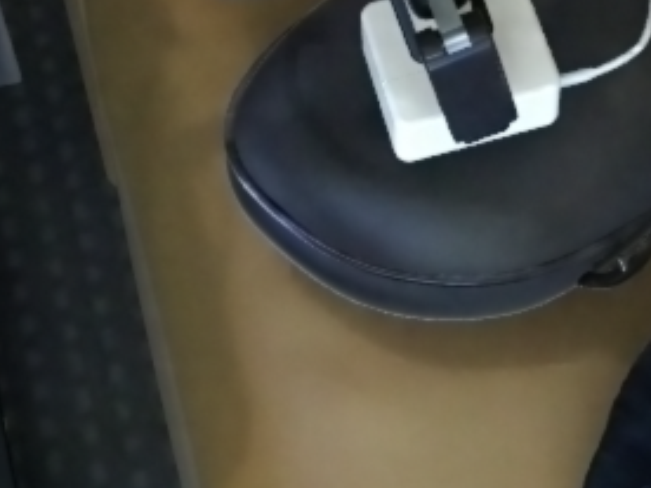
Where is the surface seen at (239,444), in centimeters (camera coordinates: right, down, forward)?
(-4.1, 9.6, 88.7)

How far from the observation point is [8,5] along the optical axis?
61.94 inches

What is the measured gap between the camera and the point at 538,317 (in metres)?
0.876

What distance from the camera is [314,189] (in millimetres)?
837

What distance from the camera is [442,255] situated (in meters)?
0.813

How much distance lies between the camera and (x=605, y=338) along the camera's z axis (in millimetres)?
868

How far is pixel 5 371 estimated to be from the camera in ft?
4.550

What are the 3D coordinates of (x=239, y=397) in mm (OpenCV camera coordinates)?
(-42, 74, 895)

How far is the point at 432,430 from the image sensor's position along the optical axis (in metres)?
0.855

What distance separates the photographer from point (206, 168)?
0.957 metres

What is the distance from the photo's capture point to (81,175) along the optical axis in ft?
4.847
